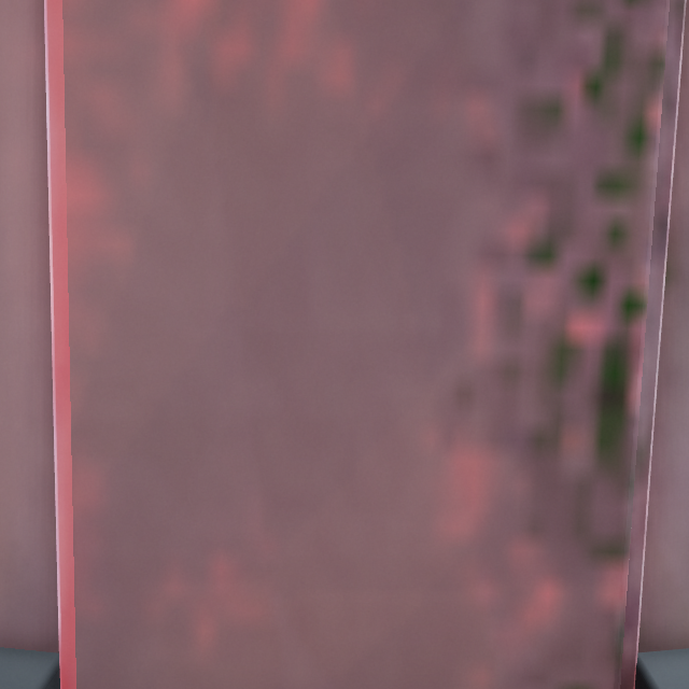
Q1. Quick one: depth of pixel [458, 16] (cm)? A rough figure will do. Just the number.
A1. 8

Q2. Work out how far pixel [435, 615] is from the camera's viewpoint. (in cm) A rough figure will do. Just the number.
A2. 8

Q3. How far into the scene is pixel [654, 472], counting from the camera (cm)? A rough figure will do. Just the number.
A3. 9

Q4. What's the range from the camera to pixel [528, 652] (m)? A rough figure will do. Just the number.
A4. 0.09

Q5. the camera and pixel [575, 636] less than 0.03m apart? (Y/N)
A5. N.

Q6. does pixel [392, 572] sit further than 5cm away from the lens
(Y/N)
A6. Y.

